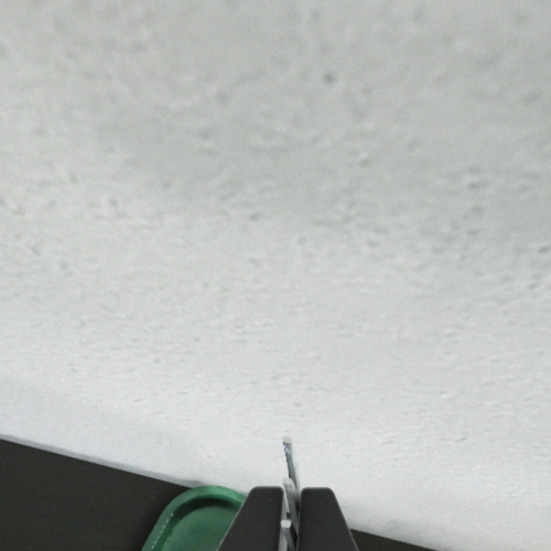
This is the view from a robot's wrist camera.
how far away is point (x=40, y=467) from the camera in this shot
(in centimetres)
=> 39.1cm
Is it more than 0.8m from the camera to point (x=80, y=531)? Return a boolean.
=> false
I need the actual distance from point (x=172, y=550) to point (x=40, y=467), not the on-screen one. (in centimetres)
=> 6.5cm
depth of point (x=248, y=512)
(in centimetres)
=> 11.1cm
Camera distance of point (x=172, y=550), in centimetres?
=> 38.4cm
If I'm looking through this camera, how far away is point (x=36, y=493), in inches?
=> 15.2in
